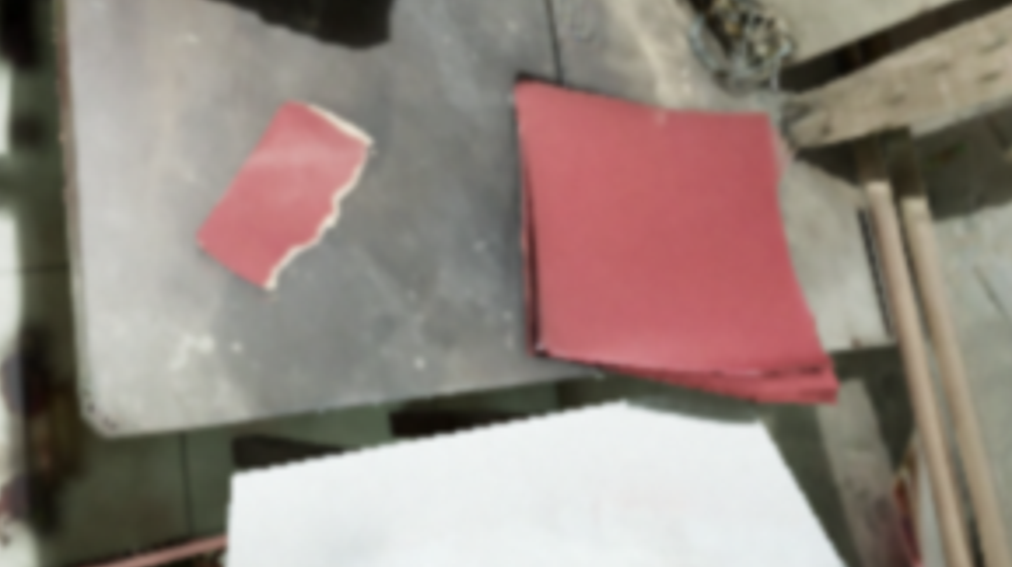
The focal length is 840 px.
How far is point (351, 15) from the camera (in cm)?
59.6
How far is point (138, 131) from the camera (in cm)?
50.8
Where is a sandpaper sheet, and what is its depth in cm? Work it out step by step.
Position in the image: (614, 215)
Edges: (664, 108), (687, 370)
Size in the image = sqrt((687 - 664)**2 + (370 - 108)**2) = 263 px
True size ~ 21.8 cm
Depth = focal length * true size / size in the image = 840 * 21.8 / 263 = 69.6 cm
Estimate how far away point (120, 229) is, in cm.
49.3
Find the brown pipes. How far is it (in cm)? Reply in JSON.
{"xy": [996, 547], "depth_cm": 82.1}
